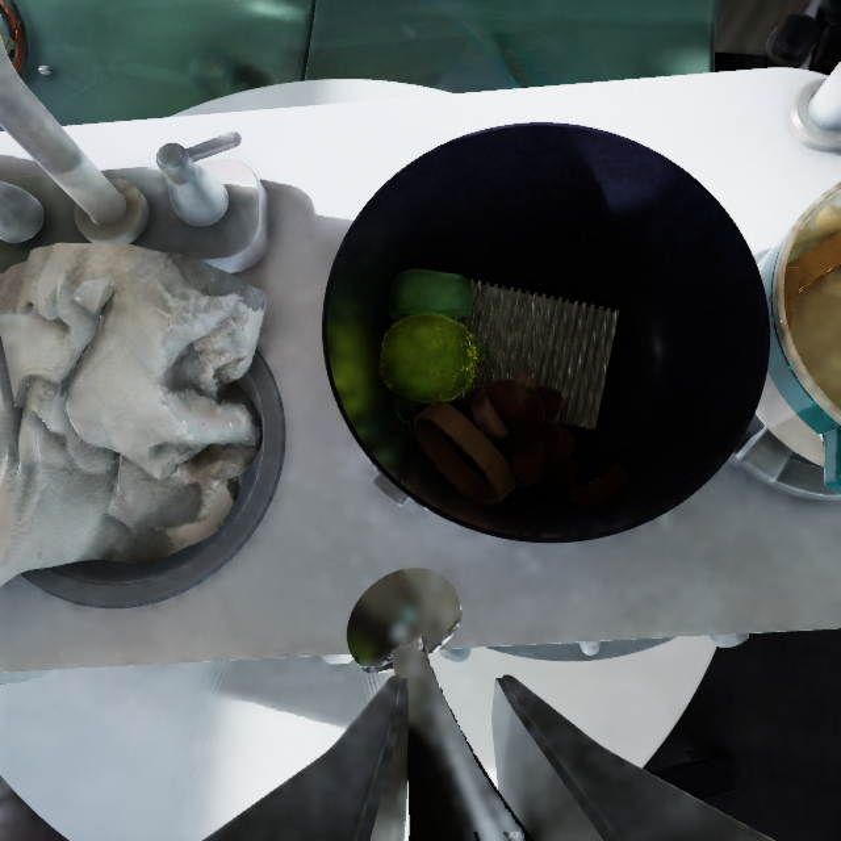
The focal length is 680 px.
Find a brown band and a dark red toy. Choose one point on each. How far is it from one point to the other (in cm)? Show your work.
Brown band: pixel (448, 469), depth ≈ 29.4 cm
Dark red toy: pixel (535, 452), depth ≈ 27.8 cm
Gap in the image plane ≈ 3.6 cm
Depth gap = 29.4 − 27.8 = 1.6 cm
Distance = √(gap in the image plane² + depth gap²) = √(3.6² + 1.6²) = 3.9 cm
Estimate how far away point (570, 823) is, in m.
0.059
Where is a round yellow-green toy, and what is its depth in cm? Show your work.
Pixel: (419, 343)
Edges: (382, 349), (476, 365)
Size in the image = √((476 − 382)² + (365 − 349)²) = 95 px
True size ≈ 4.1 cm
Depth = focal length × true size ÷ size in the image = 680 × 4.1 ÷ 95 = 29.3 cm
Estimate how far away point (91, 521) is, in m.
0.344
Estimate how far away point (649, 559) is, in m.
0.328
